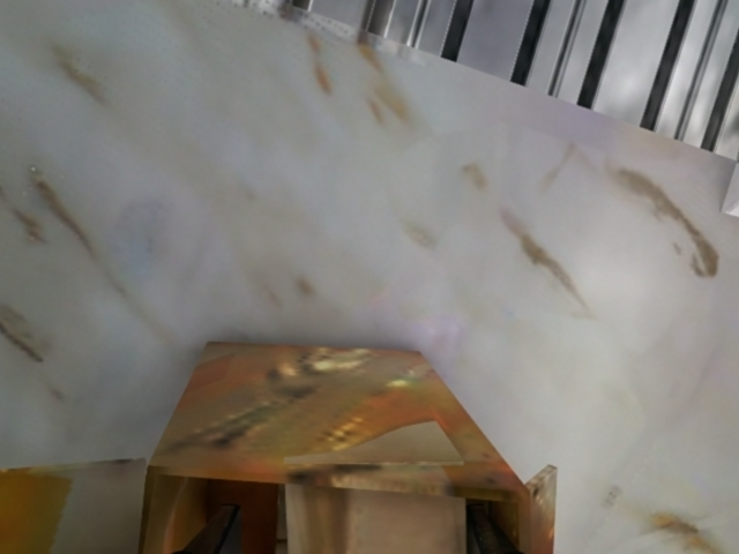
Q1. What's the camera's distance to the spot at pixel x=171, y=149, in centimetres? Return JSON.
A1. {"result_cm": 26.1}

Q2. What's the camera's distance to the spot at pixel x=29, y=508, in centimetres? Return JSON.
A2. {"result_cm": 13.5}

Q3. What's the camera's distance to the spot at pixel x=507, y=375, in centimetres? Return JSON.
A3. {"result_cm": 30.1}

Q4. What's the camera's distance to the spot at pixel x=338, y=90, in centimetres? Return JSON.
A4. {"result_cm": 26.9}

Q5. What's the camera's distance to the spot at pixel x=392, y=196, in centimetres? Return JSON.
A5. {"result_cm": 27.9}

